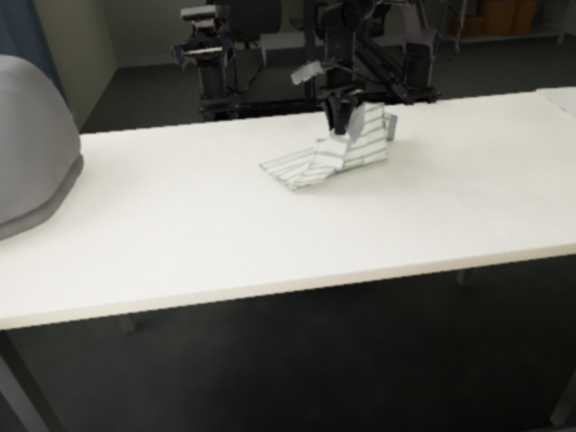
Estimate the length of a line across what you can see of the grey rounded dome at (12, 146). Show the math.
Real size ≈ 36.7 cm
Edges: (5, 238), (20, 58)
Apparent size = sqrt((20 - 5)^2 + (238 - 58)^2) = 181 px
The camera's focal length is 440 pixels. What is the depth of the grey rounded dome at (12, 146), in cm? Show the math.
Distance from the camera = focal length * real size / apparent size = 440 * 36.7 / 181 = 89.2 cm
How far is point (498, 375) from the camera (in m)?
1.405
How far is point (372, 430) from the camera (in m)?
1.277
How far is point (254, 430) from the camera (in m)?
1.292
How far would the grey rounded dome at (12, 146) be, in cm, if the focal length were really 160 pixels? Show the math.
Distance from the camera = focal length * real size / apparent size = 160 * 36.7 / 181 = 32.4 cm
